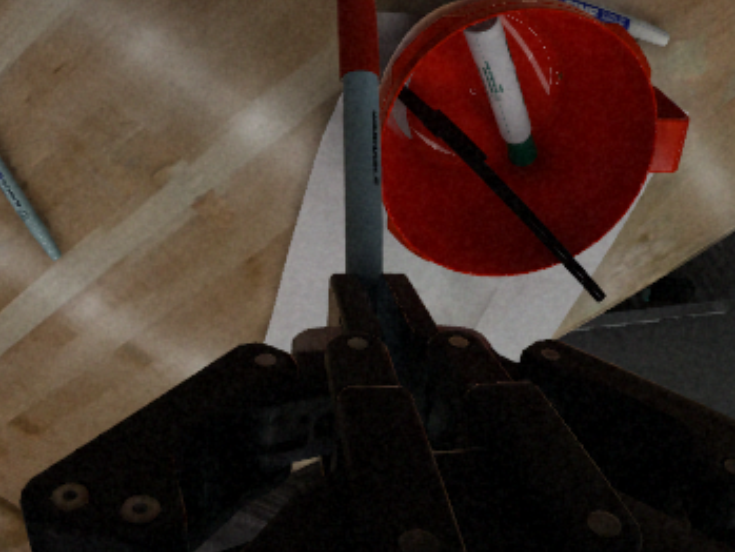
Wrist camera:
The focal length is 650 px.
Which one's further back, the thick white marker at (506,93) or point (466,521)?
the thick white marker at (506,93)
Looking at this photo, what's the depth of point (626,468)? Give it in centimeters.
11.8 centimeters
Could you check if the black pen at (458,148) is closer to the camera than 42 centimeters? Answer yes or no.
yes
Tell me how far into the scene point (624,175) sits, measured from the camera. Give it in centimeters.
31.2 centimeters
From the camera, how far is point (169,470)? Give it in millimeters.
84 millimeters
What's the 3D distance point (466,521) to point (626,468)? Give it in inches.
2.0 inches
